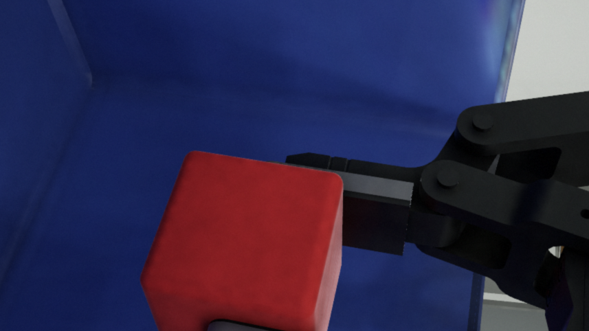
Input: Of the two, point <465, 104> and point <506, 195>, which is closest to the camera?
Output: Point <506, 195>.
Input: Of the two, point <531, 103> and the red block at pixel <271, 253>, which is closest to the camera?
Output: The red block at pixel <271, 253>.
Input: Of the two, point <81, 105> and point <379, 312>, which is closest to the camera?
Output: Point <379, 312>.
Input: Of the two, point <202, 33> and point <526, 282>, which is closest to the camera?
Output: Point <526, 282>.
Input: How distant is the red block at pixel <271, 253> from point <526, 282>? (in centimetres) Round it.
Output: 7 cm.
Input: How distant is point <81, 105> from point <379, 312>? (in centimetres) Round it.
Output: 15 cm.
